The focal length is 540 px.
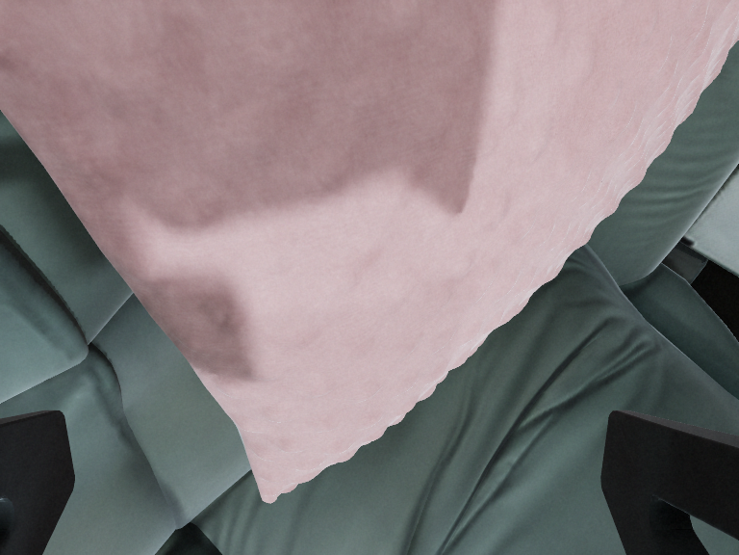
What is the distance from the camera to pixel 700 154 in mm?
581

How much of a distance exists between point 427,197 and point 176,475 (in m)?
0.281

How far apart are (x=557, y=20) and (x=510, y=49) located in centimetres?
1.4

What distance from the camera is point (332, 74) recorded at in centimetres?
10.1

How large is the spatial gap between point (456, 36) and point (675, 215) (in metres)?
0.651

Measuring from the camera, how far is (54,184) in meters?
0.144

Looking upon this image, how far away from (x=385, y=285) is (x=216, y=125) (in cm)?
5.8

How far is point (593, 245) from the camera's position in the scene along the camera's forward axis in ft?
2.282

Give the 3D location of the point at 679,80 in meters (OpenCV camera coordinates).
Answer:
(0.113, -0.072, 0.197)

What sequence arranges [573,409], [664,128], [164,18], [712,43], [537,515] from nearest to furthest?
1. [164,18]
2. [712,43]
3. [664,128]
4. [537,515]
5. [573,409]

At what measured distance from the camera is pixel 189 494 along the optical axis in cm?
37.7

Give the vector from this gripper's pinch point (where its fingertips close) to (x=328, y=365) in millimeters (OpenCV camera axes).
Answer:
(-6, -4, 57)

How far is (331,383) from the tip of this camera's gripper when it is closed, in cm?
6.2

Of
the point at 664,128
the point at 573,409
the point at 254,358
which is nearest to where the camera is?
the point at 254,358

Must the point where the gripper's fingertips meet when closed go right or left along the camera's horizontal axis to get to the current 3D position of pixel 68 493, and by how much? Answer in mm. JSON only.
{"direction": "left", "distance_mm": 44}

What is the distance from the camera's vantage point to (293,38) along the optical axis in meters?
0.095

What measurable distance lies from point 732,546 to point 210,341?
0.579 m

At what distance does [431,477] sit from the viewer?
0.490 m

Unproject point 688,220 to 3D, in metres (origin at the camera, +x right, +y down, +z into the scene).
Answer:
(0.402, -0.072, 0.685)

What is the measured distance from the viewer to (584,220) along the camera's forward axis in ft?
0.712

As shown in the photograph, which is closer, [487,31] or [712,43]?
[487,31]

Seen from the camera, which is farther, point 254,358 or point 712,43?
point 712,43

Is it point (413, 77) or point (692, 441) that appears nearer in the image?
point (692, 441)

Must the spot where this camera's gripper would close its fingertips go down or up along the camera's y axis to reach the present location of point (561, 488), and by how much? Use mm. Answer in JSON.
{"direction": "down", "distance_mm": 169}

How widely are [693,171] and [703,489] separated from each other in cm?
64.1

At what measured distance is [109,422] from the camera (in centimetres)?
23.2

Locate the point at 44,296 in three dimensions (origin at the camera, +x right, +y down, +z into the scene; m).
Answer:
(-0.094, 0.005, 0.157)
